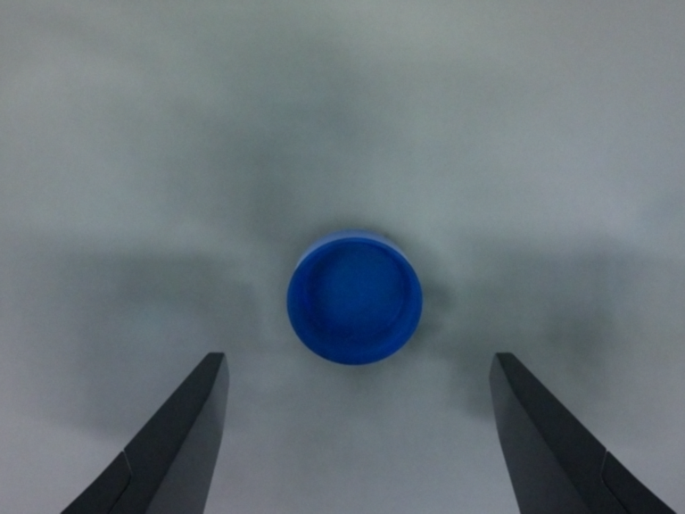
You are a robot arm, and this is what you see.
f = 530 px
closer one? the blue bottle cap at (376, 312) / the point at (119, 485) the point at (119, 485)
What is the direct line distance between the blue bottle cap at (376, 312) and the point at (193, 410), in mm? 72 millimeters
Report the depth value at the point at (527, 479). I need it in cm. 11 centimeters
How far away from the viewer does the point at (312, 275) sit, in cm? 16 centimeters
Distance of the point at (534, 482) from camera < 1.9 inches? nope
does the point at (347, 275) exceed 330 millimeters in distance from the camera nope
